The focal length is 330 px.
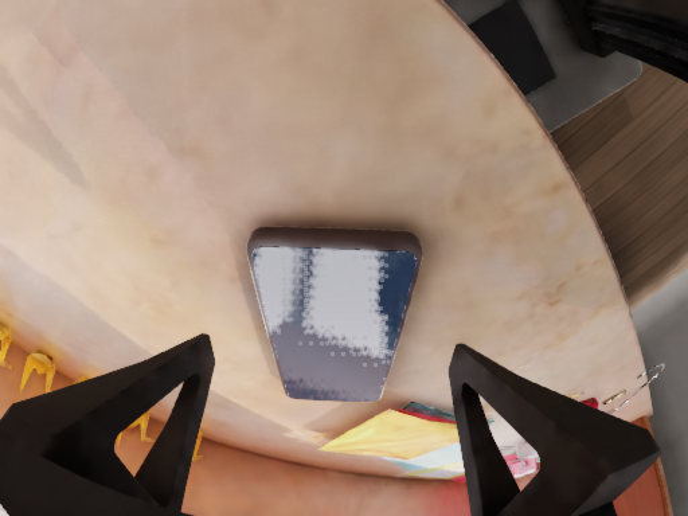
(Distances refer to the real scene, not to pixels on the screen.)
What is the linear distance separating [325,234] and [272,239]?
2.2 centimetres

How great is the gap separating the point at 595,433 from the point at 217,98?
144 millimetres

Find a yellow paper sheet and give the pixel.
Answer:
(407,440)

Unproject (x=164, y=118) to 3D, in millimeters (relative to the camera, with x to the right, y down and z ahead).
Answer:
(-69, -54, 106)

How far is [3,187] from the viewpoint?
0.120 meters

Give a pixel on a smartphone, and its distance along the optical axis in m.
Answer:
(347, 292), 0.154 m

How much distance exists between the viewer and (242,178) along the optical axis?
0.411 ft

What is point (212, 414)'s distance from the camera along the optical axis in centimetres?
32.9

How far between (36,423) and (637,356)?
0.442 metres

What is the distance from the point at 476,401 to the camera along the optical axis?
98 mm

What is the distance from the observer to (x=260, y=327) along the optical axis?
0.644 feet

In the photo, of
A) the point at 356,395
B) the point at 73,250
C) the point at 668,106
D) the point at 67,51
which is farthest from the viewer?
the point at 668,106

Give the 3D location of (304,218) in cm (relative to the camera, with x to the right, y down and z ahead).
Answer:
(-1.7, -1.7, 13.9)

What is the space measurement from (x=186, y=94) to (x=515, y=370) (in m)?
0.289

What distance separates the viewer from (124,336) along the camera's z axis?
0.219 metres

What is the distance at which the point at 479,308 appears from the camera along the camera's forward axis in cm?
18.0

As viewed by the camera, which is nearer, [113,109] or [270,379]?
[113,109]

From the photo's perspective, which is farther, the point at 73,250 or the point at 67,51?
the point at 73,250

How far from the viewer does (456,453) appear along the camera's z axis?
433 mm
